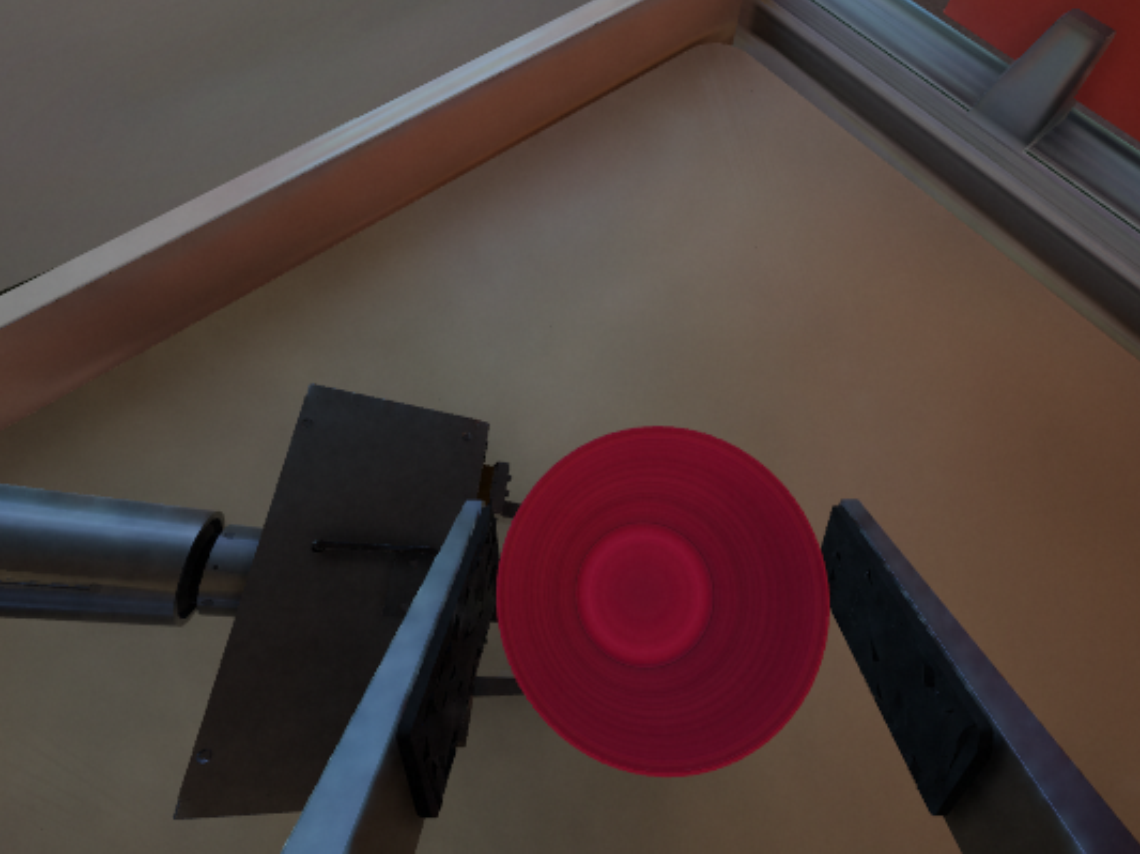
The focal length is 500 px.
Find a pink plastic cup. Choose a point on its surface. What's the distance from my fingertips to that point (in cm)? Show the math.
Where the fingertips would meet: at (661, 543), depth ≈ 11.8 cm
Pink plastic cup: at (604, 566), depth ≈ 19.3 cm
Ahead = object depth − fingertip depth = 19.3 − 11.8 = 7.5 cm
Right of the fingertips ≈ -1.5 cm
Down from the fingertips ≈ 2.7 cm
Distance = √(ahead² + right² + down²) = √(7.5² + (-1.5)² + 2.7²) = 8.1 cm
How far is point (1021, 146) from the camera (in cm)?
40.1
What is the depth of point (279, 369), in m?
0.386
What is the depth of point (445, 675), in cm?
8.0
